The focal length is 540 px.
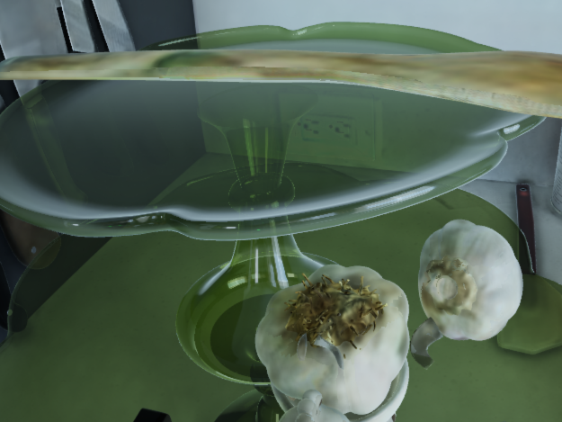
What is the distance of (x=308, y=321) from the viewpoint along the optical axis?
165 millimetres

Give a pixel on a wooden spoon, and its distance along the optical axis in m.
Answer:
[473,84], 0.149 m

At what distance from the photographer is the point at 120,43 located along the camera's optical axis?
1.673 feet

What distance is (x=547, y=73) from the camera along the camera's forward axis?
5.57 inches

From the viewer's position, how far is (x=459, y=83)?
0.151m

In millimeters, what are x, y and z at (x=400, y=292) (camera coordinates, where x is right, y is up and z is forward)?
(40, -28, 179)

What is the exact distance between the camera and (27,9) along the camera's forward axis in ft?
1.285

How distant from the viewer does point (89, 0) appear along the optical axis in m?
0.467

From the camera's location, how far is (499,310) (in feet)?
0.697

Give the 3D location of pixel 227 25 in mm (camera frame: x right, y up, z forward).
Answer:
(-70, 221, 630)

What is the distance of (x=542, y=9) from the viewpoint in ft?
1.560

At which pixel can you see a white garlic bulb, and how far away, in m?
[346, 309], 0.165 m

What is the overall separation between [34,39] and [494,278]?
1.285 feet
